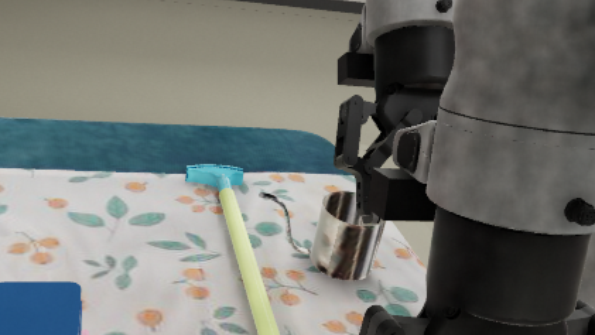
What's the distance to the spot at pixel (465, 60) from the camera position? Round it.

32 cm

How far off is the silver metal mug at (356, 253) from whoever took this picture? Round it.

73 cm

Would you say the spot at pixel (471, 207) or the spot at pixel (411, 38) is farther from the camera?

The spot at pixel (411, 38)

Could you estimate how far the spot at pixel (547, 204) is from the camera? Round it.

30 cm

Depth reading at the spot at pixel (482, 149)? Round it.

31 cm

